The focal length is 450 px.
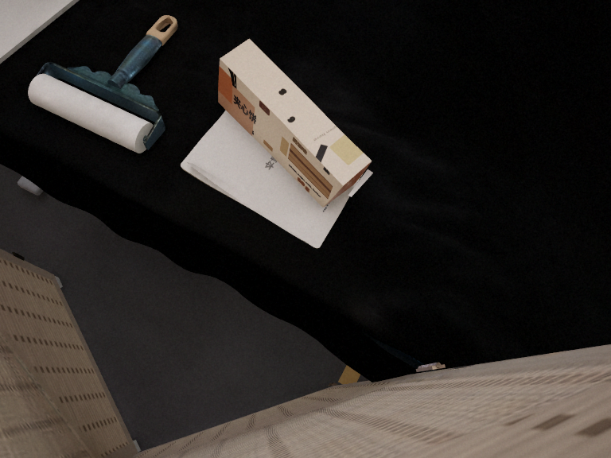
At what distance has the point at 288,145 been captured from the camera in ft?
1.767

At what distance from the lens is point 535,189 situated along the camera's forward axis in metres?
0.620

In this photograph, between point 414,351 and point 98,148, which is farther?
point 98,148

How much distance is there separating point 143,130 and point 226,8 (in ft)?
0.850

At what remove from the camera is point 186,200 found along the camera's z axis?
559mm

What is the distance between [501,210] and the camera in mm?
604

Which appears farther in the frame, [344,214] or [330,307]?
[344,214]

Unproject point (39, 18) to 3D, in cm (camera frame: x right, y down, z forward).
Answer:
(-38.1, -30.1, 62.5)

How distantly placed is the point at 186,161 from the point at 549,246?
482 mm

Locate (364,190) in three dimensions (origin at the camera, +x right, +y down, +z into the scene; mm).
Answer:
(77, -51, 593)

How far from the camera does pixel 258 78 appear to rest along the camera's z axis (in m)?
0.533

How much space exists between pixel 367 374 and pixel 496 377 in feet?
1.319

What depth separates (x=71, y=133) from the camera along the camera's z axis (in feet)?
1.878

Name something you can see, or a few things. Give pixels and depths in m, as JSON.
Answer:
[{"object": "thin white booklet", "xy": [250, 166], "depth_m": 0.584}, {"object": "lint roller", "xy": [91, 119], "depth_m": 0.546}]

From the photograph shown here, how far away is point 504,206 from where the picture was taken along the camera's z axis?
1.990 feet

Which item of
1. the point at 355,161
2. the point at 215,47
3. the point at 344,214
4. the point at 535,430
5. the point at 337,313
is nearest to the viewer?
the point at 535,430

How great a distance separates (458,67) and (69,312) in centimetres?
107.1

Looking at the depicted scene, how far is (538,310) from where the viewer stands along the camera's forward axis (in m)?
0.561
